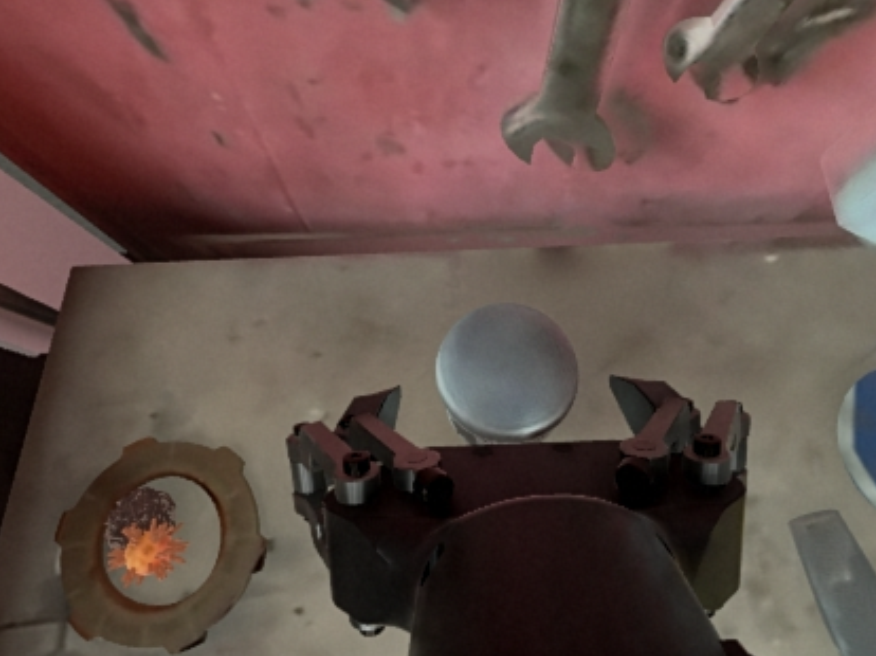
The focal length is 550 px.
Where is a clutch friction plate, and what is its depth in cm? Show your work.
Pixel: (134, 470)
Edge pixels: (57, 531), (264, 559)
Apparent span = sqrt((264 - 57)^2 + (559 - 531)^2) = 209 px
Physical span ≈ 10.2 cm
Distance = focal length * physical span / apparent span = 550 * 10.2 / 209 = 26.8 cm
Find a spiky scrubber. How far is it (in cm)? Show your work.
Pixel: (147, 557)
Edge pixels: (129, 495), (157, 579)
Apparent span = sqrt((157 - 129)^2 + (579 - 495)^2) = 89 px
Physical span ≈ 4.2 cm
Distance = focal length * physical span / apparent span = 550 * 4.2 / 89 = 26.0 cm
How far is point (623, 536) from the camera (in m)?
0.084
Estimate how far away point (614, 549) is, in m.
0.079
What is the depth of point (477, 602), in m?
0.073
